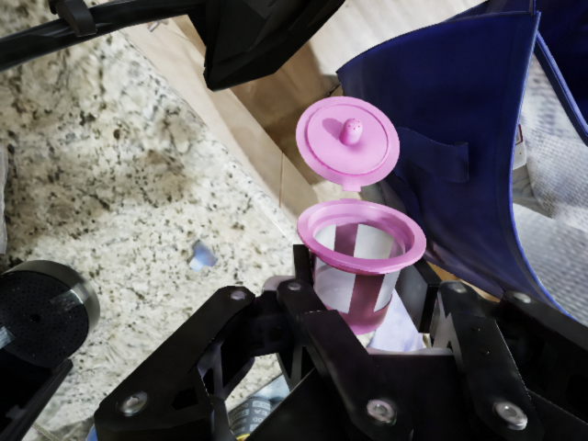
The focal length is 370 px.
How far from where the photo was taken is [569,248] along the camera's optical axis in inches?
13.73

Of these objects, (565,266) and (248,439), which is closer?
(248,439)

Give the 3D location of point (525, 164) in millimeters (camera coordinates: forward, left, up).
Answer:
(618, -388, 93)

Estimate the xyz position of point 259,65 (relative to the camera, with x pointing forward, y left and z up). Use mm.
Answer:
(95, 9, 40)

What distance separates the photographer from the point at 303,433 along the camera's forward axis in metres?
0.073

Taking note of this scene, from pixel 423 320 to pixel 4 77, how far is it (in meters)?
0.447

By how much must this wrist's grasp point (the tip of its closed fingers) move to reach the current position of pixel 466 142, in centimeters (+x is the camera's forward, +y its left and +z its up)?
(10.4, -10.3, 7.8)

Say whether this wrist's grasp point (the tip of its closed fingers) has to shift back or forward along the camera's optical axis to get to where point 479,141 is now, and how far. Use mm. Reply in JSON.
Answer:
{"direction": "forward", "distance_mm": 94}

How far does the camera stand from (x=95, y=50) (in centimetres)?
36.2

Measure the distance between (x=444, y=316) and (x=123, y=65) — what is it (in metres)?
0.381

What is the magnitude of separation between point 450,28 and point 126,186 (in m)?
0.347

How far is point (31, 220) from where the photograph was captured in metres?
0.417

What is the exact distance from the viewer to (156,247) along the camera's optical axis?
43.1 cm

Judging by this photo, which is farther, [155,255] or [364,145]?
[155,255]

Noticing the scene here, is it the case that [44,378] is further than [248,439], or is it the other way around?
[44,378]

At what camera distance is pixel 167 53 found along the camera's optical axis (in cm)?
64.6

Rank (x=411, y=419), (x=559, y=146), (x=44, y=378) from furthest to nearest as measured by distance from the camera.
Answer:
(x=559, y=146) → (x=44, y=378) → (x=411, y=419)

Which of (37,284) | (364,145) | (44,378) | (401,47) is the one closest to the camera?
(364,145)

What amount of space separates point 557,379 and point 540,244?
33.5 cm

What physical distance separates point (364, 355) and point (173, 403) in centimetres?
4.3

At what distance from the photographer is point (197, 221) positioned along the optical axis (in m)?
0.422

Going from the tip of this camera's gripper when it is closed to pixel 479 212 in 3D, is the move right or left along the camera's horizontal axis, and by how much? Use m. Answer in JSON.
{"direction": "right", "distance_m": 0.122}

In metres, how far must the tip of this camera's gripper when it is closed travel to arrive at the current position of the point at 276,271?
0.281

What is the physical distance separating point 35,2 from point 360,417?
450mm

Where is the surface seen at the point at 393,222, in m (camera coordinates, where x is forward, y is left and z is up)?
(0.165, -0.045, -0.001)

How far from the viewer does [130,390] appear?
0.078 m

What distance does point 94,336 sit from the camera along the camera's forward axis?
46.9cm
